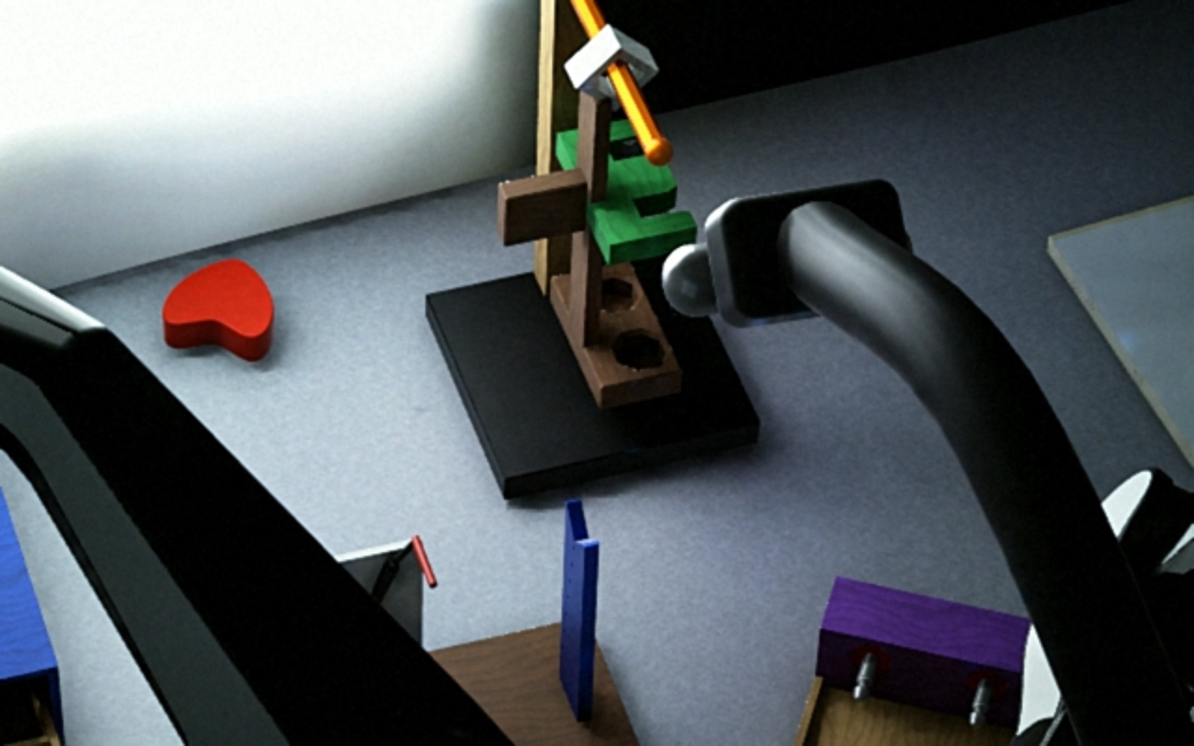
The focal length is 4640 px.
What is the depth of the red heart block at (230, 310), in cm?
227.9
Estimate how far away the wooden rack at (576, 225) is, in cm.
217.7
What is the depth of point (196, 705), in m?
1.532
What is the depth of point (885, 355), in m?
1.487
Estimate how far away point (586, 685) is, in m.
2.097
